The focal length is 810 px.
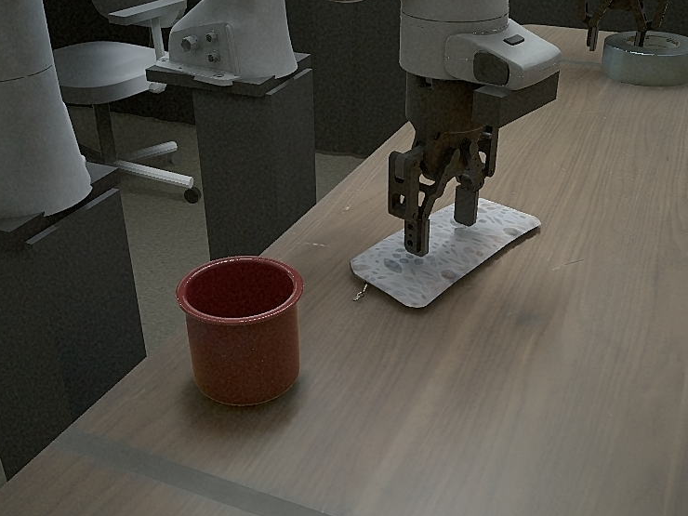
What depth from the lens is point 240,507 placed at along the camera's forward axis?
1.670 feet

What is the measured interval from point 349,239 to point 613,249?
257mm

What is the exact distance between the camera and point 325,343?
2.162 ft

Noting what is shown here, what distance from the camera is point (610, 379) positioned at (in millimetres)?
614

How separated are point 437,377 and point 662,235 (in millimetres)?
332

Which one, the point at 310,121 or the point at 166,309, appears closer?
the point at 310,121

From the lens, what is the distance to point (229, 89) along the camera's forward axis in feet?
3.997

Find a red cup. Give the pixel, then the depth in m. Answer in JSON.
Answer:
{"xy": [255, 361], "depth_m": 0.568}

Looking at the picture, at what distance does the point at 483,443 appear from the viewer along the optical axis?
1.823 ft

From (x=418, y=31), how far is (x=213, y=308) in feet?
0.890

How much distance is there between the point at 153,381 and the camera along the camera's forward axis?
0.619 metres

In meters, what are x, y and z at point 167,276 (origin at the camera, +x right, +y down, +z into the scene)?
(-0.528, 0.056, 2.442)

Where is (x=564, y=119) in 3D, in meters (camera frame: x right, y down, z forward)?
(0.299, -0.187, 1.100)

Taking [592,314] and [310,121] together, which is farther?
[310,121]

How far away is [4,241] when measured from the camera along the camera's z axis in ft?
2.646

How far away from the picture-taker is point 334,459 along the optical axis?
54.4 centimetres

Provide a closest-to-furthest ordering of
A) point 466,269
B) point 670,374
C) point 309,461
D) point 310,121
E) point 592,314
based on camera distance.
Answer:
point 309,461
point 670,374
point 592,314
point 466,269
point 310,121

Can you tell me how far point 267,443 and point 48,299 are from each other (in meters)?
0.399
